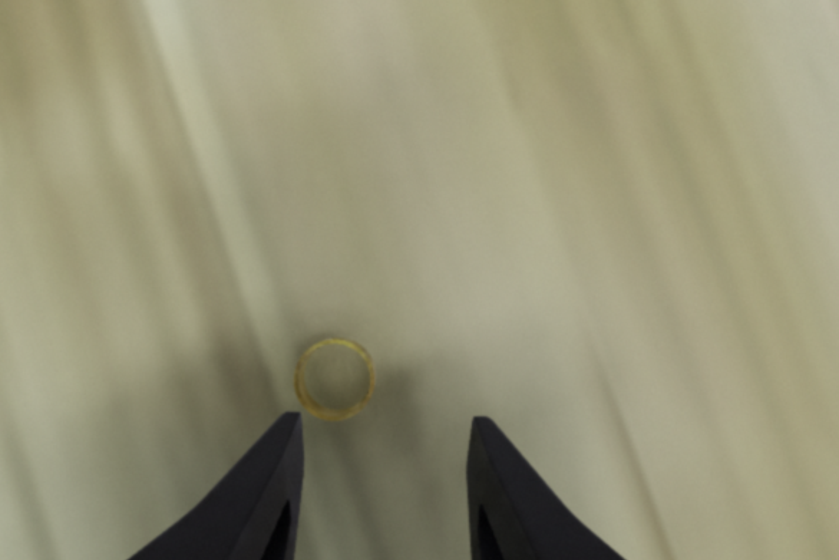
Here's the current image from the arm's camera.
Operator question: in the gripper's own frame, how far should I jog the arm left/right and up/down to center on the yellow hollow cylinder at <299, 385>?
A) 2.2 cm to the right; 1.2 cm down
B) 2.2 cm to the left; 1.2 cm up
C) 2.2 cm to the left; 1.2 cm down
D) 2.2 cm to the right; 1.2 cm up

C)

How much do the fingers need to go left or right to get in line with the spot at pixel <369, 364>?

0.5 cm to the left.

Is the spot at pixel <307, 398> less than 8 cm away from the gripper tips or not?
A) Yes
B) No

A)

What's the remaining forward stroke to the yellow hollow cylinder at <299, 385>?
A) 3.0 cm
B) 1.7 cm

A)

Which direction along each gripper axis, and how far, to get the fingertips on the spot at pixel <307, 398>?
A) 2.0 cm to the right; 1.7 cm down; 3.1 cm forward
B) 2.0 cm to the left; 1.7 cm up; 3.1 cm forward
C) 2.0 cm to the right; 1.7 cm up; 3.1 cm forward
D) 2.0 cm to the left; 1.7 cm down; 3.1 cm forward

D)

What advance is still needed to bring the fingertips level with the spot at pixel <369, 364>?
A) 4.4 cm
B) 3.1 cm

B)

